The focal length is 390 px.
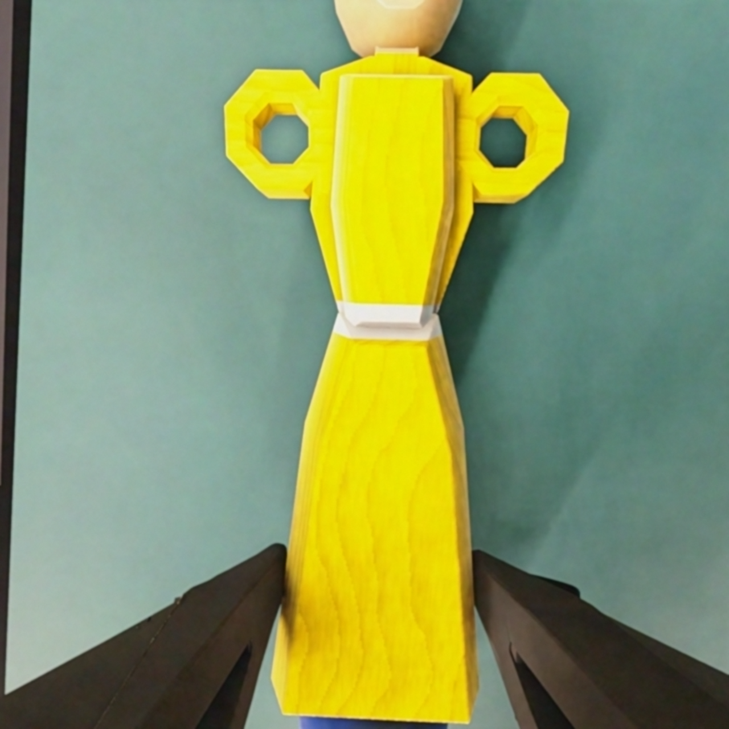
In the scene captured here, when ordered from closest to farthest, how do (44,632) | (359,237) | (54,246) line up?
1. (359,237)
2. (54,246)
3. (44,632)

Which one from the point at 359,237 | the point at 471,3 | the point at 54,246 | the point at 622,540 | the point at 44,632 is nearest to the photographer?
the point at 359,237

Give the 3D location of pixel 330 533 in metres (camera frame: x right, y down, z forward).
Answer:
(-0.007, 0.033, 0.077)

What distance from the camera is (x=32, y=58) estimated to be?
0.097 m

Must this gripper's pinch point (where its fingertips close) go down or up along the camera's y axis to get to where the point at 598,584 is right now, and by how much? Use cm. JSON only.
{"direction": "down", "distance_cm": 3.4}

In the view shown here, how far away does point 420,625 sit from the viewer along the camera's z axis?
0.264ft

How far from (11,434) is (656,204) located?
0.208 metres

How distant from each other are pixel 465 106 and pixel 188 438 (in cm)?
12.0

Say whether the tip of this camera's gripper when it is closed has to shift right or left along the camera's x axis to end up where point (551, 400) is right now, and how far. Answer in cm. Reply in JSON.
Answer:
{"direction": "right", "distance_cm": 5.5}

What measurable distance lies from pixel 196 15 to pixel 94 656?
0.423 feet

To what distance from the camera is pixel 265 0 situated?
92 mm

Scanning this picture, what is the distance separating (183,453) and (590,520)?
5.60 inches

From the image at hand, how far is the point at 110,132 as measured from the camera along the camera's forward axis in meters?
0.101

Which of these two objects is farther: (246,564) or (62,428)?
(62,428)

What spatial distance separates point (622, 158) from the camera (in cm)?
10.1

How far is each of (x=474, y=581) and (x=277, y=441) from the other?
7.1 centimetres

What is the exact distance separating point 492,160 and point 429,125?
0.145 ft

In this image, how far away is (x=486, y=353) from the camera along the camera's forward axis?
119mm

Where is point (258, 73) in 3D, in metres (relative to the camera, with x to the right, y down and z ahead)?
(-0.020, -0.055, 0.074)

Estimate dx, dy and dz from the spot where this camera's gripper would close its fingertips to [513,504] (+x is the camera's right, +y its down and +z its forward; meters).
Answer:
(0.048, 0.001, 0.034)

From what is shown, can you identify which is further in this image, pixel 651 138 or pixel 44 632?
pixel 44 632

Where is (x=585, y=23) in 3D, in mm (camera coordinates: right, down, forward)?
(51, -80, 92)

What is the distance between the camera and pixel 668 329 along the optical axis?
115mm

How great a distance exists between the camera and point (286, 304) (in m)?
0.115

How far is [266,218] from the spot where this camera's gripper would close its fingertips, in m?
0.093

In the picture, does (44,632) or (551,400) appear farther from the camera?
(44,632)

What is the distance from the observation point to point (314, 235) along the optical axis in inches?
4.28
